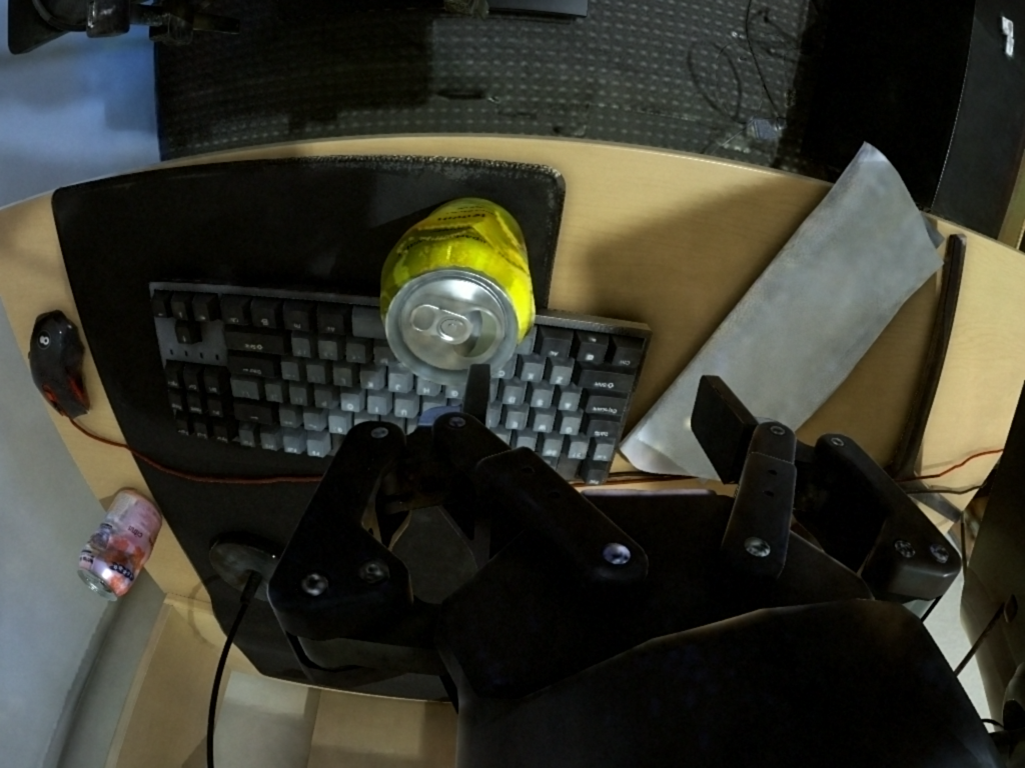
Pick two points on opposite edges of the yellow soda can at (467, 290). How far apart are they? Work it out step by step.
Physical size ≈ 6.5 cm
Opposite edges: (380, 304), (531, 281)
Size in the image = √((531 − 380)² + (304 − 281)²) = 153 px
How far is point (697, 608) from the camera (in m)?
0.07
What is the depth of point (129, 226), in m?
0.27
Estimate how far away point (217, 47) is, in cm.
76.7
